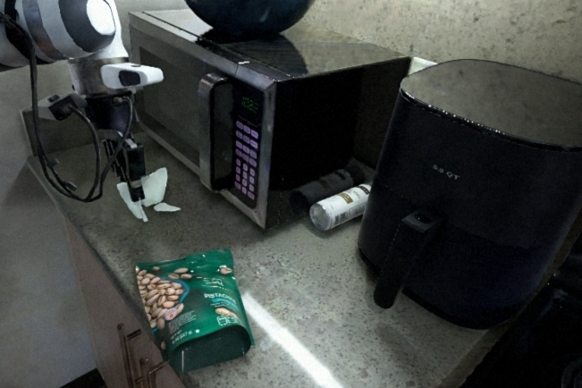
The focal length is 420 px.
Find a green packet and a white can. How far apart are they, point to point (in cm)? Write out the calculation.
Green packet: at (181, 324), depth: about 49.5 cm
White can: at (349, 199), depth: about 75.5 cm
Offset in the image plane: about 27.5 cm
Depth offset = 75.5 - 49.5 = 26.0 cm
Total distance = sqrt(offset in the image plane^2 + depth offset^2) = sqrt(27.5^2 + 26.0^2) = 37.8 cm
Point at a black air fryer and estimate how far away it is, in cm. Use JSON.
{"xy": [459, 193], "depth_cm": 51.3}
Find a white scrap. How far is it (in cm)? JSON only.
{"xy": [151, 187], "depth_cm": 74.1}
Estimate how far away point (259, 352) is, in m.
0.529
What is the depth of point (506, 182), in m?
0.473
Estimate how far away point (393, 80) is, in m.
0.748
